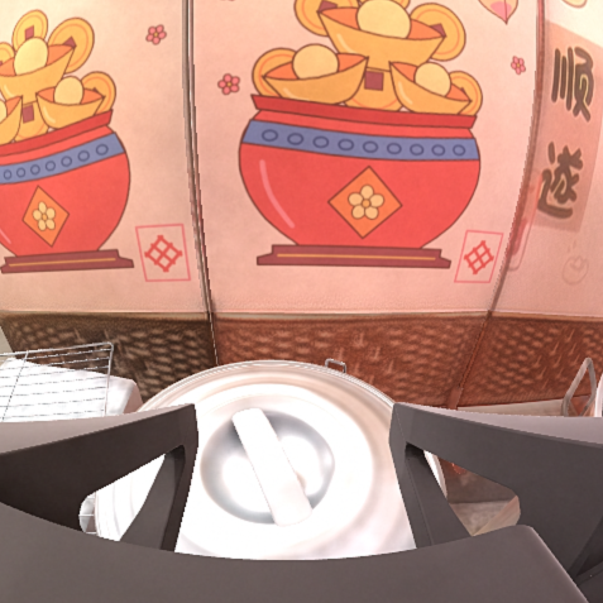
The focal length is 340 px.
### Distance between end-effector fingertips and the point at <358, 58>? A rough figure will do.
17 in

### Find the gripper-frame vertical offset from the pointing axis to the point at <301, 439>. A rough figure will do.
5 in down

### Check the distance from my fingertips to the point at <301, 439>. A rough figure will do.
9 in

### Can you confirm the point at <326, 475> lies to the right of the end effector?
Yes

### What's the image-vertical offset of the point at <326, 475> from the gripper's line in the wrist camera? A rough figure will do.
5 in down

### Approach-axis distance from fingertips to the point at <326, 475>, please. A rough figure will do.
5 in

